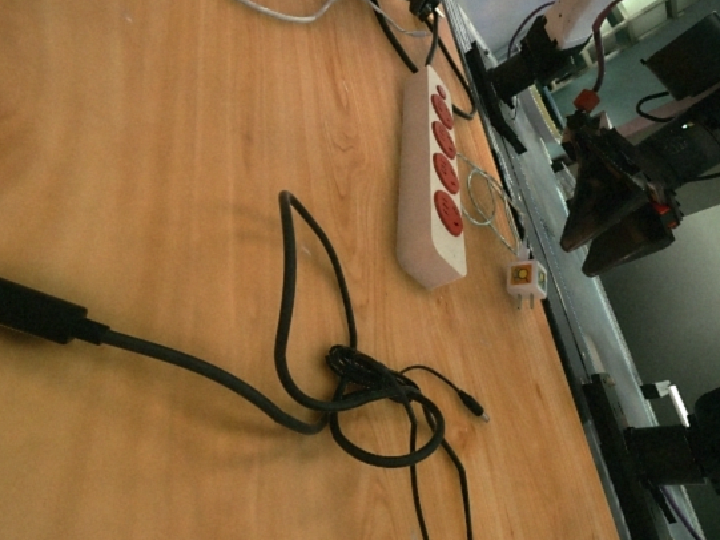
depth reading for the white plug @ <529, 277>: 40.2 cm
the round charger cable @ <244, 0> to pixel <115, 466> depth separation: 11.7 cm
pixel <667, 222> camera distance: 36.1 cm
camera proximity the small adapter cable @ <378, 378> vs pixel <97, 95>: pixel <97, 95>
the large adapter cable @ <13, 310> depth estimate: 9.5 cm
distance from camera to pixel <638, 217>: 39.7 cm
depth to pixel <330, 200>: 23.1 cm
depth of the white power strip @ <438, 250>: 25.1 cm
